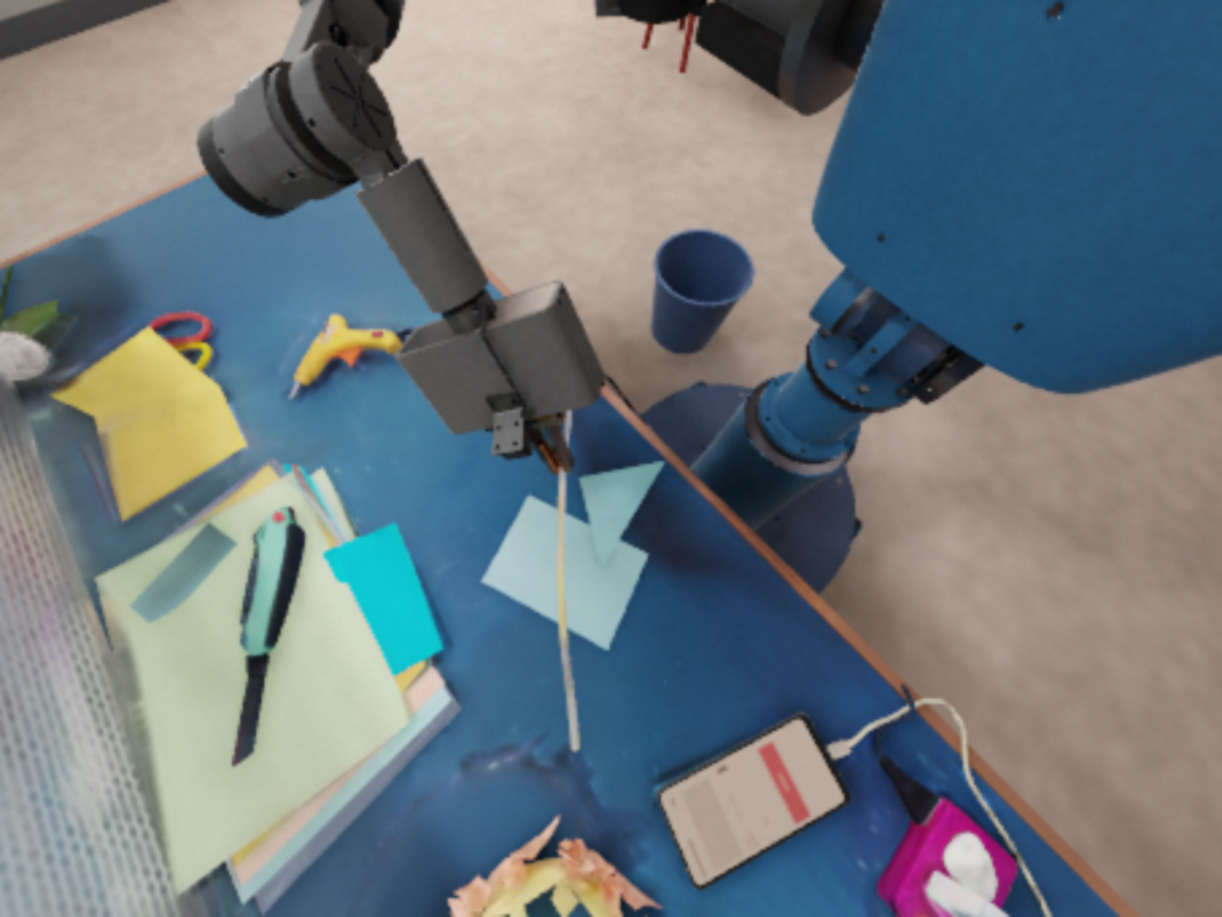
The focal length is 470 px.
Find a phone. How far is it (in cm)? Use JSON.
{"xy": [716, 837], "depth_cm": 41.0}
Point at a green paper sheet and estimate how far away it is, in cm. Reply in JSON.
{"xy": [325, 672], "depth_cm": 46.3}
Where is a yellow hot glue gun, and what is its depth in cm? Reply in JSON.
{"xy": [354, 341], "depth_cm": 61.4}
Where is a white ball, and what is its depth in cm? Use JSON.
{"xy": [6, 349], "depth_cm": 58.2}
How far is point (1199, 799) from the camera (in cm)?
102.6
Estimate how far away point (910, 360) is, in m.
0.441
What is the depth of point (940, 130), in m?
0.290
